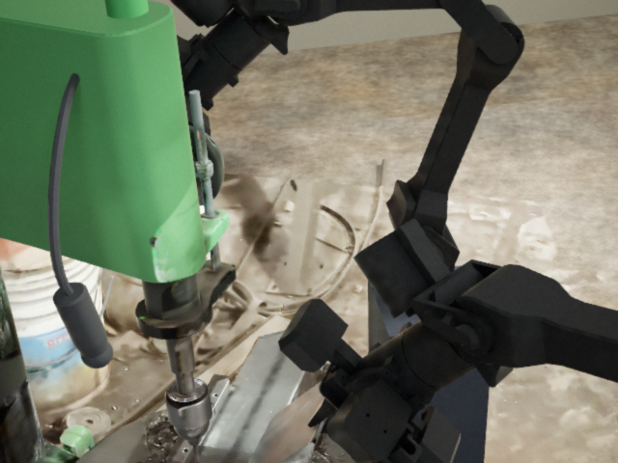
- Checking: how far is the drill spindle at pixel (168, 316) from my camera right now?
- 93 centimetres.
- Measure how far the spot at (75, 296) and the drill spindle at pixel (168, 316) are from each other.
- 15 centimetres.
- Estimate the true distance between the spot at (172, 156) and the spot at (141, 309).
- 17 centimetres.
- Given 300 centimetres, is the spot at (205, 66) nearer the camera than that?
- Yes.
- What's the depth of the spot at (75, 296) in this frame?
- 79 centimetres.
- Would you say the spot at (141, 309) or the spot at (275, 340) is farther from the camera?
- The spot at (275, 340).
